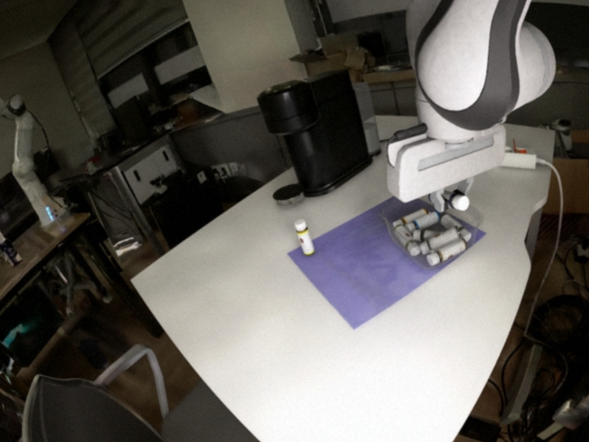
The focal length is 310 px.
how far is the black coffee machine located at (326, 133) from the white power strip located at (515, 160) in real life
Approximately 519 mm
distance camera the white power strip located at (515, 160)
Approximately 666 mm
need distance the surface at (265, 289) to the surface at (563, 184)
Approximately 1454 mm
